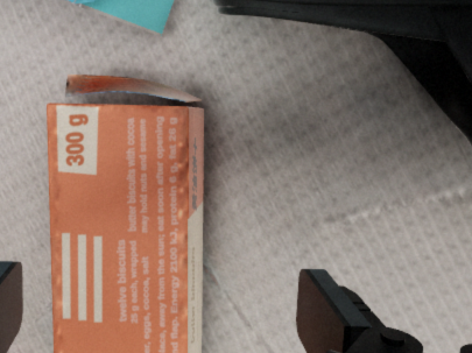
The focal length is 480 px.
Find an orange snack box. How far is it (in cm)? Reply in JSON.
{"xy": [111, 164], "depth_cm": 27.0}
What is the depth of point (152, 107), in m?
0.263
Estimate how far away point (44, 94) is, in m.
0.326
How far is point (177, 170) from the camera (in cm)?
26.3
